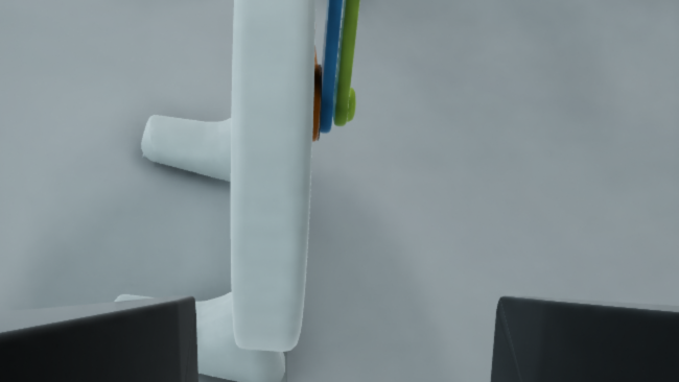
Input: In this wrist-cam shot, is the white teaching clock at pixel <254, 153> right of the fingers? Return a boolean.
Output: False
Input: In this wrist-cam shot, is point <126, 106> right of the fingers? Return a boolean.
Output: False
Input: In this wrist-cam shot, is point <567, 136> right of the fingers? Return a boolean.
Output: True
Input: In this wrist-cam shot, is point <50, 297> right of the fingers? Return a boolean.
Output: False
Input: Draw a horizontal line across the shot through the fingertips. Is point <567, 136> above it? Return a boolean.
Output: True.
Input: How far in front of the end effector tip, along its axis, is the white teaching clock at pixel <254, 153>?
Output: Along the tool axis, the white teaching clock at pixel <254, 153> sits beyond the tool tip by 3 centimetres.
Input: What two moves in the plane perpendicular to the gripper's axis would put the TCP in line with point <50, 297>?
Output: The sideways and vertical offset from the gripper's axis to point <50, 297> is 5 centimetres left and 2 centimetres down.
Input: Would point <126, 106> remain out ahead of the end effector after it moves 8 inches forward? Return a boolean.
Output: False
